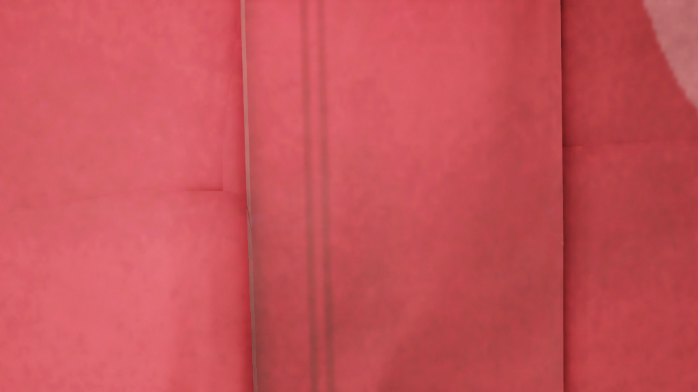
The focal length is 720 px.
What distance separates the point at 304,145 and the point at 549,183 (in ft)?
0.194

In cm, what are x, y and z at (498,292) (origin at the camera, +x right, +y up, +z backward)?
(3.6, -2.3, -17.2)

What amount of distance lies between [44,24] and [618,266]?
15.3 cm

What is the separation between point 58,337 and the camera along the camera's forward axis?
0.587ft

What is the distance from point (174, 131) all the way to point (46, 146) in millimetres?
32

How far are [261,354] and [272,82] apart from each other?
6.5cm

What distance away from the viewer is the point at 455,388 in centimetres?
17.4

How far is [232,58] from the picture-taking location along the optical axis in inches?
6.83

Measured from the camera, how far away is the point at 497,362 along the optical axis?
0.569ft

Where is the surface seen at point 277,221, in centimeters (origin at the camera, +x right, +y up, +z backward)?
(-1.7, -0.6, -17.0)

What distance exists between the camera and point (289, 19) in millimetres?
168

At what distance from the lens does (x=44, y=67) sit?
0.569 ft

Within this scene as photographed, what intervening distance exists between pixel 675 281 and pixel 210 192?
0.119 metres

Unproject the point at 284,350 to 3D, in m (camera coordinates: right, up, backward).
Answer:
(-0.015, -0.037, -0.172)

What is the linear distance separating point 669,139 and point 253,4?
10.8 centimetres

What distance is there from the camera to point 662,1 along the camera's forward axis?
178mm

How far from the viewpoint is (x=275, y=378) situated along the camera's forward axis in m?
0.173

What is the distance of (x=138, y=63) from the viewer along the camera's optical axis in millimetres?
174
